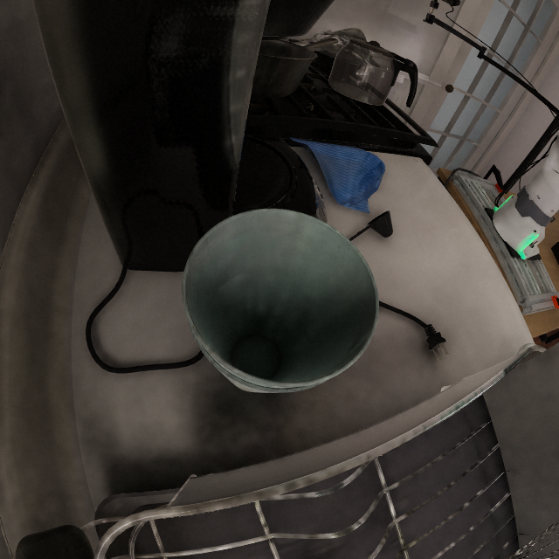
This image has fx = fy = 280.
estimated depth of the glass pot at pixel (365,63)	44 centimetres
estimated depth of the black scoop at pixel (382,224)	34 centimetres
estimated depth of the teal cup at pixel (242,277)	18 centimetres
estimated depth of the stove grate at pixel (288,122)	41 centimetres
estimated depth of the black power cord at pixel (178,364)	23 centimetres
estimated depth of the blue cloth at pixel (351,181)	40 centimetres
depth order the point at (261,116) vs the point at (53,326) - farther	the point at (261,116)
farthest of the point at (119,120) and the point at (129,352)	the point at (129,352)
